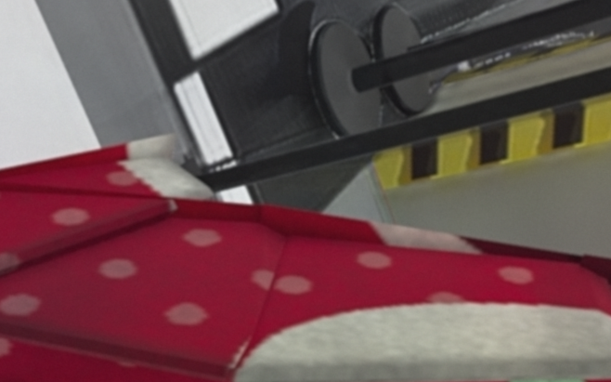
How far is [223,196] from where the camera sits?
2.051m

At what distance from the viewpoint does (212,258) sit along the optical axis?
9.83 inches

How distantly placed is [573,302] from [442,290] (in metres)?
0.032

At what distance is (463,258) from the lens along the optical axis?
0.260m

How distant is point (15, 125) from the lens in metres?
0.575

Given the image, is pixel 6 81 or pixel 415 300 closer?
pixel 415 300

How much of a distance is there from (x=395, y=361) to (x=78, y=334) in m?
0.066

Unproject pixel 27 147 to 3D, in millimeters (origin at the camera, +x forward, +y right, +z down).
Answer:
(579, -154, -24)

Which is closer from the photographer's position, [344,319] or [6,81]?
[344,319]

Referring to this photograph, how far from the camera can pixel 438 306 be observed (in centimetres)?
23.6

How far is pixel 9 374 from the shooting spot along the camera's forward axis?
292 millimetres

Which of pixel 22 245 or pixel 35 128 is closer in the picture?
pixel 22 245

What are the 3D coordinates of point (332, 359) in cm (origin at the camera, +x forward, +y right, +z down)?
(21.2, 0.6, 3.5)

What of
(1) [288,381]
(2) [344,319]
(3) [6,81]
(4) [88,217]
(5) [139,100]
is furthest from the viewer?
(5) [139,100]

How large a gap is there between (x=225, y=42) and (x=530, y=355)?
199.1 centimetres

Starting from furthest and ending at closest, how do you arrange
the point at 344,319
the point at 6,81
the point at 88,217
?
the point at 6,81
the point at 88,217
the point at 344,319

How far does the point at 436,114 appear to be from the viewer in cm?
167.6

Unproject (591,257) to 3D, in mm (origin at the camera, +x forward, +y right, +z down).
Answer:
(258, 73, 17)

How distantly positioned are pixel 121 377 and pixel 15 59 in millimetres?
337

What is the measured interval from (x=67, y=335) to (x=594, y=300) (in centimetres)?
12.2

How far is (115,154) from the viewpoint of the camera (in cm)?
28.7

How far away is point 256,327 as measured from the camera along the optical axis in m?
0.224

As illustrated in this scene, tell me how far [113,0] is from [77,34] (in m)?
0.135
